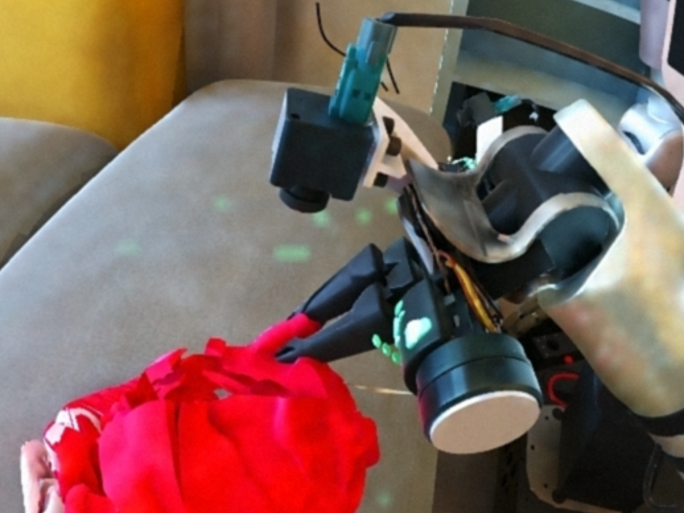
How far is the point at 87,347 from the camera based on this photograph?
1.349 feet

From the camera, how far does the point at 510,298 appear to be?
19.9cm

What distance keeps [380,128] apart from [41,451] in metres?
0.298

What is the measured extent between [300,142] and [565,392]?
29.53 inches

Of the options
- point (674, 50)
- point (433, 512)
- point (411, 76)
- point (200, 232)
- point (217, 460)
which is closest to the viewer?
point (217, 460)

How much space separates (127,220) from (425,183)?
0.472m

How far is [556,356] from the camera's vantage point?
0.796 metres

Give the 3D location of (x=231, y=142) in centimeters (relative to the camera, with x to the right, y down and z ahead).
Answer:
(-16.7, -17.6, 73.4)

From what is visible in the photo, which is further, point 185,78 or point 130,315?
point 185,78

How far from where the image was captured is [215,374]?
9.07 inches

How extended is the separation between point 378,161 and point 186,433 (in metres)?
0.141

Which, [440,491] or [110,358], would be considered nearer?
[110,358]

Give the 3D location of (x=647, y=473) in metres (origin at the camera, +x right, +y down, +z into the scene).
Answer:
(0.165, 0.112, 0.213)

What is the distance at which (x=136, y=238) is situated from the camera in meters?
0.535

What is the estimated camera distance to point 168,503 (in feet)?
0.636

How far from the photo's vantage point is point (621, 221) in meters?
0.168

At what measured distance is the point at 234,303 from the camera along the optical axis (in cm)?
48.0

